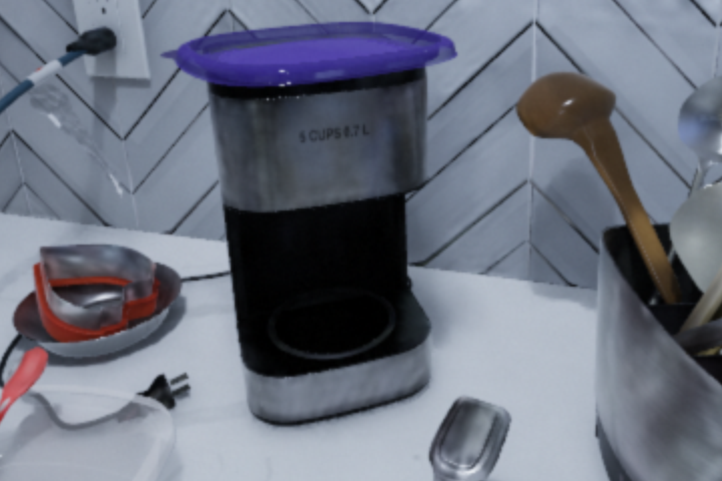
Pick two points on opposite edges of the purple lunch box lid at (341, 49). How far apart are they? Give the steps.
Physical size ≈ 17.0 cm
Edge pixels: (178, 66), (451, 39)
Size in the image = √((451 − 178)² + (66 − 39)²) = 274 px
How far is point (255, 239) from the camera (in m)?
0.570
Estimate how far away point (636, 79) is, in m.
0.605
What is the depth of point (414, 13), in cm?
63.9
